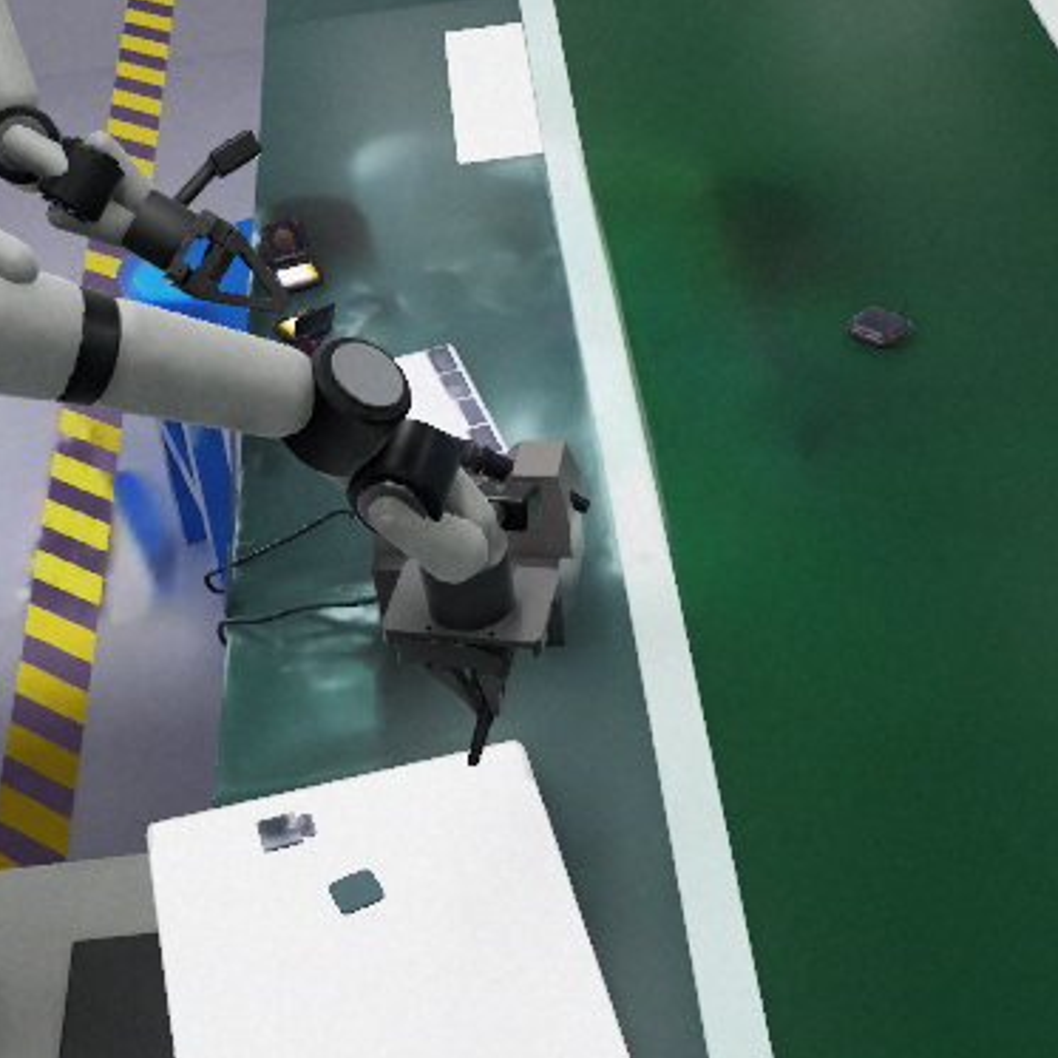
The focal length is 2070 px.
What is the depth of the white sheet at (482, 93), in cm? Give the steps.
True span ≈ 8.7 cm
Opposite edges: (451, 98), (533, 87)
Apparent span = sqrt((533 - 451)^2 + (98 - 87)^2) = 83 px
Distance from the camera = focal length * true span / apparent span = 2070 * 8.7 / 83 = 217.0 cm
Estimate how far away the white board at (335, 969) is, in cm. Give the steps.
True span ≈ 26.5 cm
Opposite edges: (170, 1010), (578, 911)
Apparent span = sqrt((578 - 170)^2 + (1010 - 911)^2) = 420 px
Distance from the camera = focal length * true span / apparent span = 2070 * 26.5 / 420 = 130.6 cm
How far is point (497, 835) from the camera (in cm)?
137.5
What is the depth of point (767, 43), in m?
2.21
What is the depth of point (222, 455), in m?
2.54
